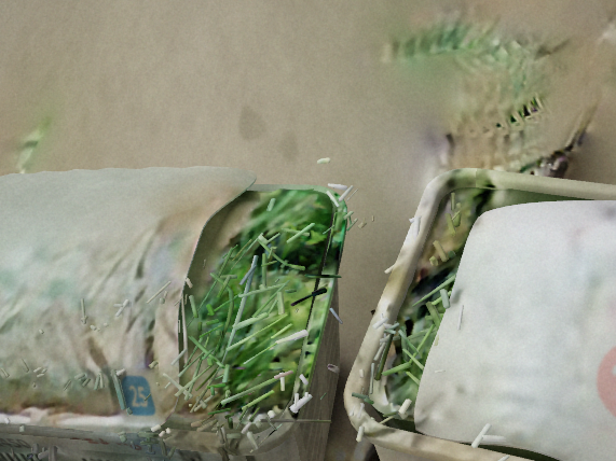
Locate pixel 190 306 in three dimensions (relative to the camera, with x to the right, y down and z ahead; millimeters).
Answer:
(-145, 94, 1029)

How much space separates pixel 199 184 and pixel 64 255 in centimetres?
20.1

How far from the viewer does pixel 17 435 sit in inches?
40.81

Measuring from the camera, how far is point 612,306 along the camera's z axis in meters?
0.907

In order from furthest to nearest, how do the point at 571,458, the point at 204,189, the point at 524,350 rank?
the point at 204,189, the point at 524,350, the point at 571,458

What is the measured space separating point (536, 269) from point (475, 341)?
0.121 metres

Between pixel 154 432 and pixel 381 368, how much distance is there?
0.880 ft

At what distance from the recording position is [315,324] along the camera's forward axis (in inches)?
40.81

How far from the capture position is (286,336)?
1.009m

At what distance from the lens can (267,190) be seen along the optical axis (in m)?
1.244

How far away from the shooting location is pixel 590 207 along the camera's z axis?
1023mm

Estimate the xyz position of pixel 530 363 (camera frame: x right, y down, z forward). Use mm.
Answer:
(232, 139, 880)

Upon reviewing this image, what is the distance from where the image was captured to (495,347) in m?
0.900

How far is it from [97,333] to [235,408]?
0.615ft

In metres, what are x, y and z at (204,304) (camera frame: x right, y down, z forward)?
(-0.129, 0.092, 1.036)

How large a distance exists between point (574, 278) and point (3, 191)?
31.70 inches

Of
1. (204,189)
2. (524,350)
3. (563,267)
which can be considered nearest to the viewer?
(524,350)

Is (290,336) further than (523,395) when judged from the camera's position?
Yes

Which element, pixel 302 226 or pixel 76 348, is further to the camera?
pixel 302 226

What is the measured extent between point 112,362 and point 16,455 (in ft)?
0.763

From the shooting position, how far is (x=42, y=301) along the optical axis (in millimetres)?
1003

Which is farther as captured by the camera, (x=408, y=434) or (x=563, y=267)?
(x=563, y=267)

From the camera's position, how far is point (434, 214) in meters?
1.148
